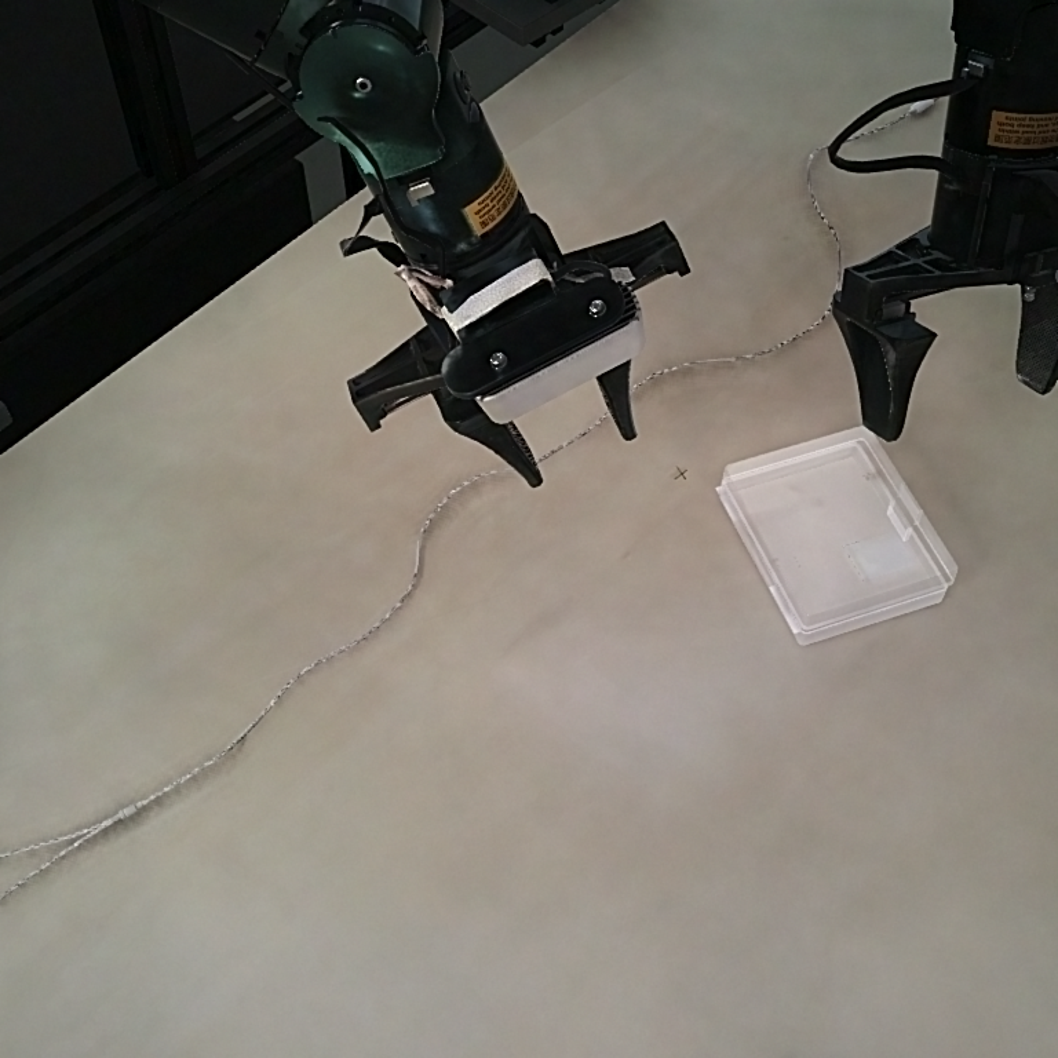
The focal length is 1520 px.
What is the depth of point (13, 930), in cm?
71.5
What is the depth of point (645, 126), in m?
1.054
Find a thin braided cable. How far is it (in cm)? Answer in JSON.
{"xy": [131, 807], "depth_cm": 73.9}
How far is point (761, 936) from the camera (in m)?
0.711
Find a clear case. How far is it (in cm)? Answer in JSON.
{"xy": [875, 535], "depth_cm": 81.1}
